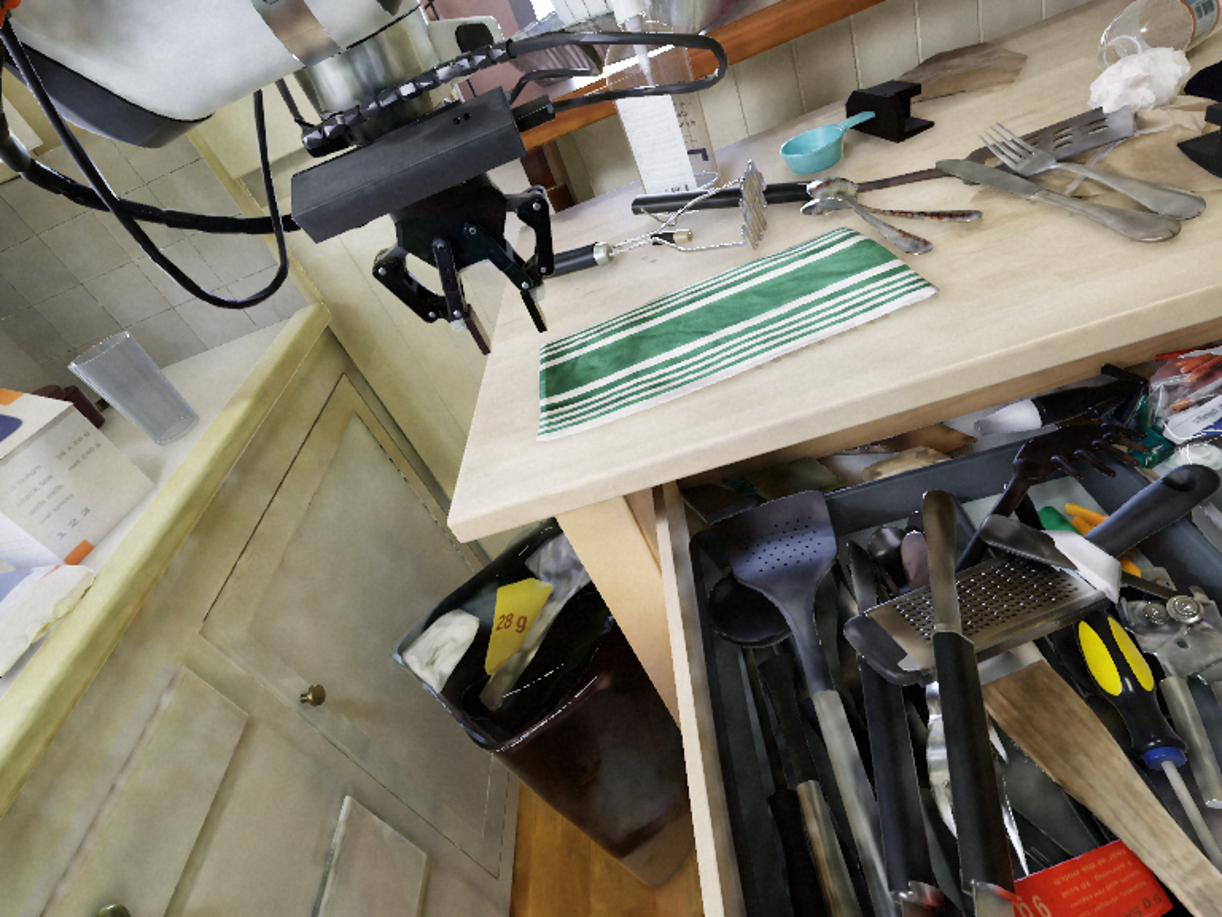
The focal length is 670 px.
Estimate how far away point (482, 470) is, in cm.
55.1
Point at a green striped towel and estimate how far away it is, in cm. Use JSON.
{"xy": [754, 322], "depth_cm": 56.0}
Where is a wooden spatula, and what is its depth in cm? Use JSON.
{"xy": [1092, 764], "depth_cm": 37.6}
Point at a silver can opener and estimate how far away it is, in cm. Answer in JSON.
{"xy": [1197, 620], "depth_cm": 40.9}
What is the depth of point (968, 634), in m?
0.435
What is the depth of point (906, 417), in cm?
66.1
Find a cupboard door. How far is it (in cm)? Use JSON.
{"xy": [322, 441], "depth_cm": 106.6}
